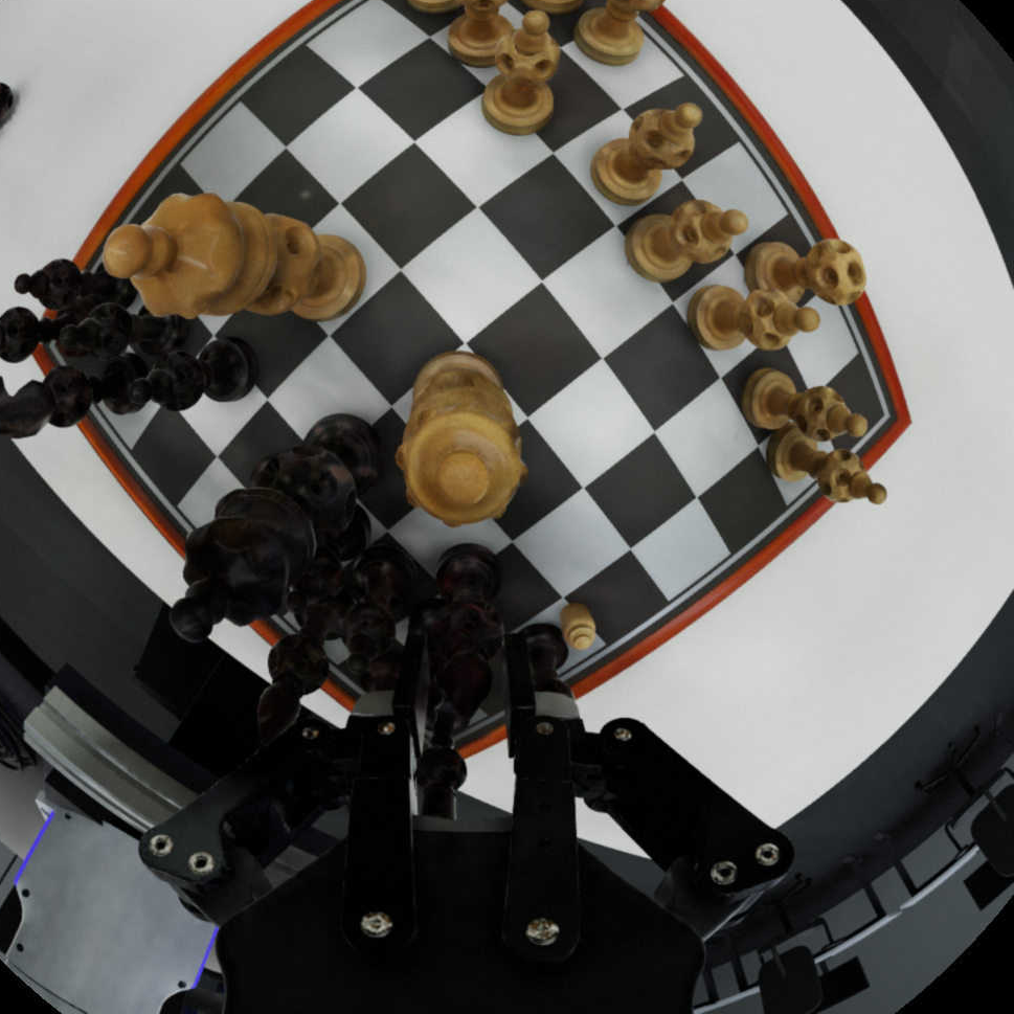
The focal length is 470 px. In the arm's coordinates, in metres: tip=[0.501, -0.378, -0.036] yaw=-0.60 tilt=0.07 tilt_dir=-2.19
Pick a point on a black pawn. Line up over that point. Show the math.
Black pawn: pixel (107, 340)
Going straight down, the gripper lands at: (468, 648)
Error right in the image ≈ -0.133 m
Error up in the image ≈ 0.114 m
Image right, in the arm's axes = (cos(yaw), sin(yaw)) = (cos(-0.60), sin(-0.60)) = (0.825, -0.565)
Image up, in the arm's axes = (-sin(yaw), cos(yaw)) = (0.565, 0.825)
Move = error right · image right + error up · image up = -0.133 · (0.825, -0.565) + 0.114 · (0.565, 0.825) = (-0.045, 0.169) m
Target = tip + move = (0.501, -0.378) + (-0.045, 0.169) = (0.456, -0.209) m
Distance to move = √((-0.045)² + 0.169²) = 0.175 m
Lined up before moving (within 0.02 m)? 0.175 ≥ 0.02, so no
